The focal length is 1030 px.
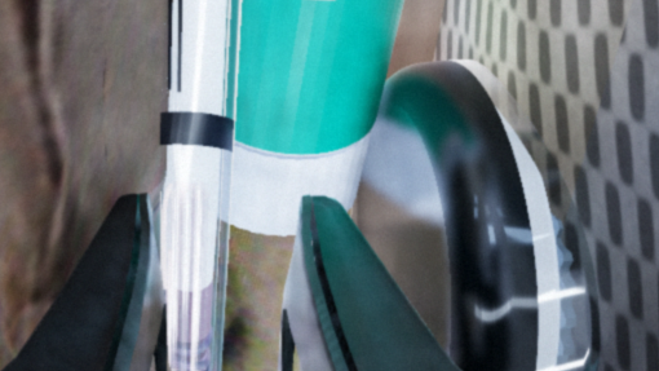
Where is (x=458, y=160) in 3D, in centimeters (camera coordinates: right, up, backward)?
(1.3, 0.3, -11.0)

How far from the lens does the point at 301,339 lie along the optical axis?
96 millimetres

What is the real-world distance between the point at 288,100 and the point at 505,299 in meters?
0.033

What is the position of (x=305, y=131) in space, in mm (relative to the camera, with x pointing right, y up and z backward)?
(-3, 6, -122)

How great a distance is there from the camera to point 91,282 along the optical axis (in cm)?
8.9

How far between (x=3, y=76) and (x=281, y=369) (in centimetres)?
4.3

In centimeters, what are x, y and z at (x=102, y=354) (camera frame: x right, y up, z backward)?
(-1.7, -1.3, -7.8)

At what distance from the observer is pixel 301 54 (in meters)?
0.115

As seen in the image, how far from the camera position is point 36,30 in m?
0.085

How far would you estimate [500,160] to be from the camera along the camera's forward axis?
0.109 metres

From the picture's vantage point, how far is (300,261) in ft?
0.323

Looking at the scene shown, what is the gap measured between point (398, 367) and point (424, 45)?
0.227ft

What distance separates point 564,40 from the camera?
0.105m

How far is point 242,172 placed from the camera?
0.415ft

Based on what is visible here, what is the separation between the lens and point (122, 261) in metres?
0.094

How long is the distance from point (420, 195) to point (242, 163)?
0.022 metres

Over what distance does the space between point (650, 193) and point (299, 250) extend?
0.033 metres

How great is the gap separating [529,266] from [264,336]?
78 mm
